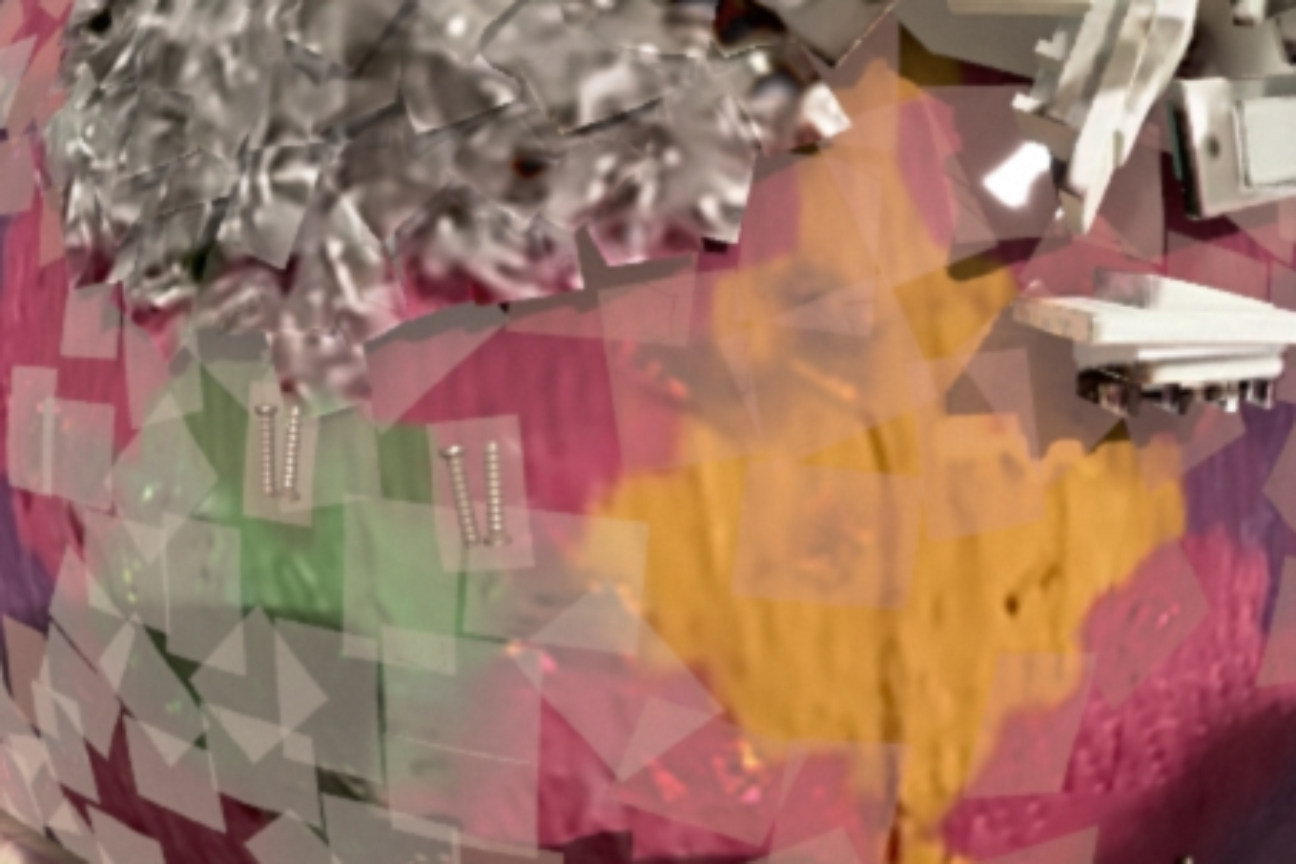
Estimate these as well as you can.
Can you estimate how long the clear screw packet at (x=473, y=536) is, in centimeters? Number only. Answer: 2.3
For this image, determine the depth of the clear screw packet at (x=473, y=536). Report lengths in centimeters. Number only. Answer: 9.7
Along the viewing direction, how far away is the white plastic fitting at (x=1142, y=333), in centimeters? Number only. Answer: 7.8
